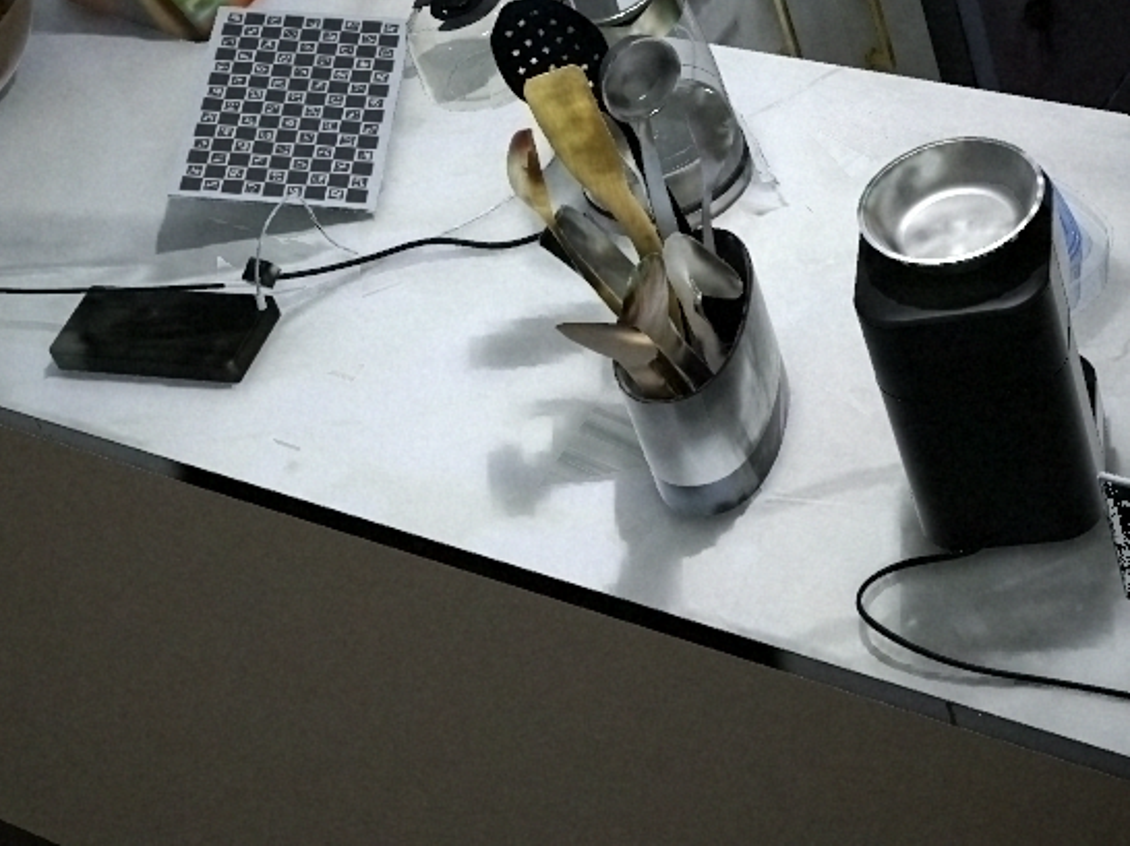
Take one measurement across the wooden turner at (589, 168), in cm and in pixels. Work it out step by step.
True span ≈ 4.2 cm
Edge pixels: (573, 176), (619, 155)
Span in the image = sqrt((619 - 573)^2 + (176 - 155)^2) = 51 px
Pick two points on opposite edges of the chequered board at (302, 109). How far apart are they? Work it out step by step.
True span ≈ 20.0 cm
Edge pixels: (192, 101), (393, 116)
Span in the image = sqrt((393 - 192)^2 + (116 - 101)^2) = 202 px
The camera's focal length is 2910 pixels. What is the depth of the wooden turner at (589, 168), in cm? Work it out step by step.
Distance = focal length * true span / span in the image = 2910 * 4.2 / 51 = 239.6 cm
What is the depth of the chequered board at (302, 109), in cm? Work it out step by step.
Distance = focal length * true span / span in the image = 2910 * 20.0 / 202 = 288.1 cm
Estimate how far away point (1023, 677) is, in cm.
212.9
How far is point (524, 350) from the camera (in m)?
2.571
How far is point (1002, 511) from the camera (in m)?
2.202
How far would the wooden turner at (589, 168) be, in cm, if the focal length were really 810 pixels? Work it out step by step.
Distance = focal length * true span / span in the image = 810 * 4.2 / 51 = 66.7 cm
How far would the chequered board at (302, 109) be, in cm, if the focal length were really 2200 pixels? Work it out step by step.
Distance = focal length * true span / span in the image = 2200 * 20.0 / 202 = 217.8 cm
